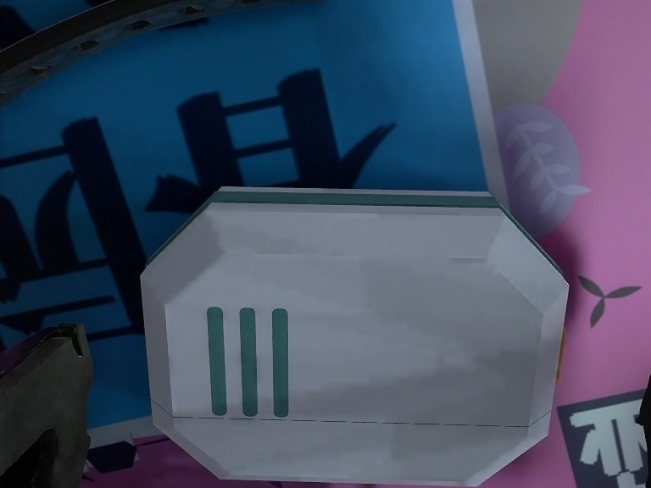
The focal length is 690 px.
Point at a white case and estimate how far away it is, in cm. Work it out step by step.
Position in the image: (322, 370)
Edge pixels: (145, 331), (564, 341)
Span in the image = sqrt((564 - 145)**2 + (341 - 331)**2) = 419 px
Real span ~ 6.0 cm
Distance from the camera = focal length * real span / span in the image = 690 * 6.0 / 419 = 9.9 cm
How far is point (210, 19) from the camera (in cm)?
10.3
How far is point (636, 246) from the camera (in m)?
0.11
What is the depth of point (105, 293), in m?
0.12
